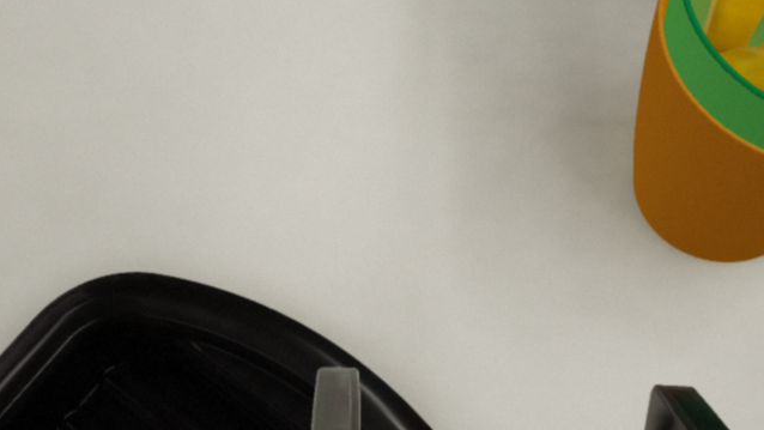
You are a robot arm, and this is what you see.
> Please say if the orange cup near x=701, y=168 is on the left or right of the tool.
right
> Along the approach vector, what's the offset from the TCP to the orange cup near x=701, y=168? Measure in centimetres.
8.1
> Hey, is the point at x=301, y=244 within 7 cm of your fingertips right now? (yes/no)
no
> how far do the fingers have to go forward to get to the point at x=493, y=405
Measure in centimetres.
10.0
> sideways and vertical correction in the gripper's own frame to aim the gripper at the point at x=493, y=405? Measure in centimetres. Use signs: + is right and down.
[1.6, 4.2]
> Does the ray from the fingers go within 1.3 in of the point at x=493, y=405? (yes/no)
no
